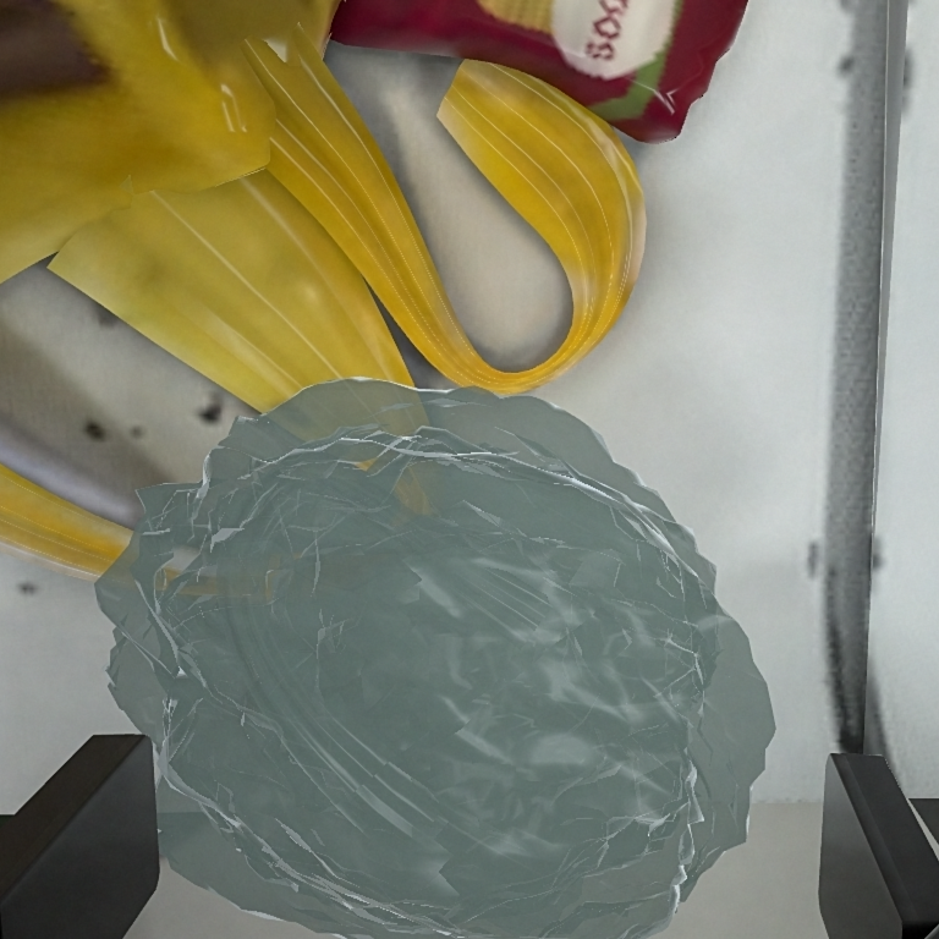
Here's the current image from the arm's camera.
whats the distance gripper tips -> the grey-green crumpled blob located at 596,726
Report lengths in cm. Reply in plain English. The grey-green crumpled blob located at 596,726 lies roughly 4.6 centimetres from the fingertips.
Estimate the gripper-frame move that brings the fingertips to pixel 47,176. Report lengths in cm. Reply in plain English. Reaching pixel 47,176 means the fingers travel 8.5 centimetres to the left, 8.1 centimetres up and 6.4 centimetres forward.
How far forward of the tool tip is pixel 20,71, along the tool axis? Report lengths in cm. Reply in plain English. The gripper's remaining advance to be level with pixel 20,71 is 5.7 centimetres.
is pixel 89,188 left of the jaws
(Y/N) Y.
Left or right of the gripper: pixel 20,71? Reply in plain English. Relative to the end effector, pixel 20,71 falls on the left.
To aim the TCP right at pixel 89,188, is that up or down in the image? Reply in plain English. In the camera picture, the jaws need to travel toward pixel 89,188 by going up.
